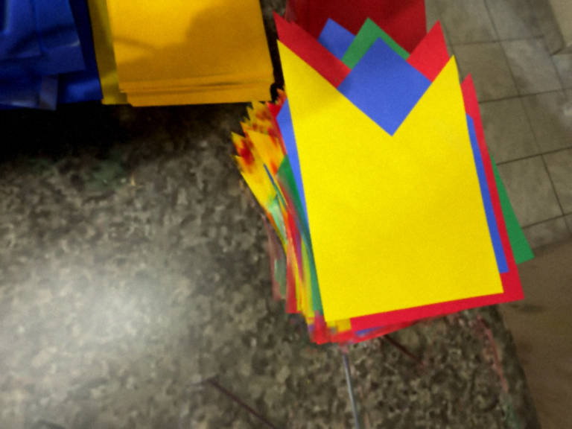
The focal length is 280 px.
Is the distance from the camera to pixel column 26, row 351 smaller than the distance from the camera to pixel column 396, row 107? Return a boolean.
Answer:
False
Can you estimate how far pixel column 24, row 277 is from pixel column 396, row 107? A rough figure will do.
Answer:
32 cm.
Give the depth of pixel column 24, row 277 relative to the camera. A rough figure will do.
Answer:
23 cm.
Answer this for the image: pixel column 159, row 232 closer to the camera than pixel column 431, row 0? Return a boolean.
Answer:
True
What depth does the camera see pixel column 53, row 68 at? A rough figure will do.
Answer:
22 cm.
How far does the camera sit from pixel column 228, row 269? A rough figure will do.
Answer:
27 cm.
